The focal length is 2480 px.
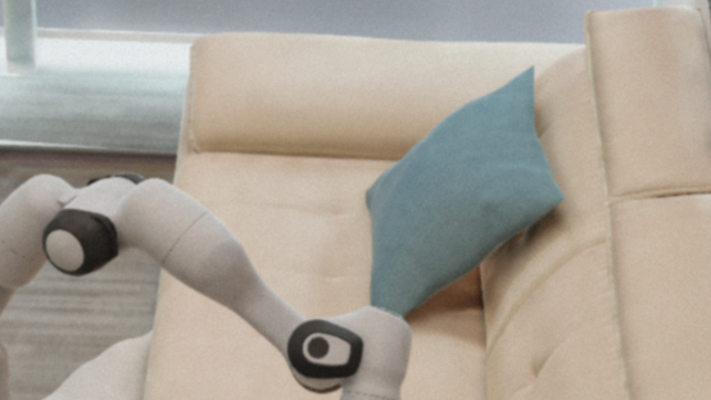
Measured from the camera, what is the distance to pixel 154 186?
3655 millimetres

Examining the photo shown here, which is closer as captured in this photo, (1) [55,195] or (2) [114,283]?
(1) [55,195]

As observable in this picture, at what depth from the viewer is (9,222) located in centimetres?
376.1

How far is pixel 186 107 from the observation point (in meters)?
5.009

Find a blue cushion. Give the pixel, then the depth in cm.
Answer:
(483, 175), 439.8 cm

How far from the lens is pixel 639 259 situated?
4.033 m

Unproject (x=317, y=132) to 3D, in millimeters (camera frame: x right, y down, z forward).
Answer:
(-74, -132, 4869)

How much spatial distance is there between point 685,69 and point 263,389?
946mm

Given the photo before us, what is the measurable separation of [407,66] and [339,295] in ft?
1.937

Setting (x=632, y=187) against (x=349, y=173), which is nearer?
(x=632, y=187)

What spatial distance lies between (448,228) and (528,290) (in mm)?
188

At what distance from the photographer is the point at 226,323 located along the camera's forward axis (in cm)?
445.1

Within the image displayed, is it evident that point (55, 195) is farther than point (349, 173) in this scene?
No

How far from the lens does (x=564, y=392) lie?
13.190 ft

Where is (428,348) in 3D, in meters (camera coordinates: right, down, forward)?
(0.130, 0.265, 4.421)

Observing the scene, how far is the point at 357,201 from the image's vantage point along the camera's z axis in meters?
4.762

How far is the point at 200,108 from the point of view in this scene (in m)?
4.904

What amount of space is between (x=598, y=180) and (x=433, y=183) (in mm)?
298
